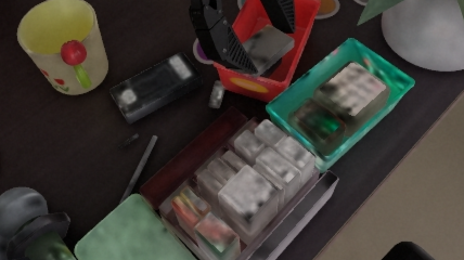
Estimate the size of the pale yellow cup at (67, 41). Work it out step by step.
Actual size ≈ 12.3 cm
Endpoints: (38, 4), (100, 82)
Size in pixels = √((100 − 38)² + (82 − 4)²) = 100 px
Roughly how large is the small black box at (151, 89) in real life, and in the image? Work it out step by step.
Actual size ≈ 10.8 cm
Endpoints: (118, 107), (194, 66)
Size in pixels = √((194 − 118)² + (107 − 66)²) = 86 px
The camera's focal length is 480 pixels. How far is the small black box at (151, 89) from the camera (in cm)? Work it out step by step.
Depth = focal length × actual size / size in pixels = 480 × 10.8 / 86 = 60.3 cm
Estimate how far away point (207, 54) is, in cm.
49.2
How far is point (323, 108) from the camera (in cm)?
53.7
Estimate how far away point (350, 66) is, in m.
0.57
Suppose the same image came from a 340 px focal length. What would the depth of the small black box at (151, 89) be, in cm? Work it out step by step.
Depth = focal length × actual size / size in pixels = 340 × 10.8 / 86 = 42.7 cm
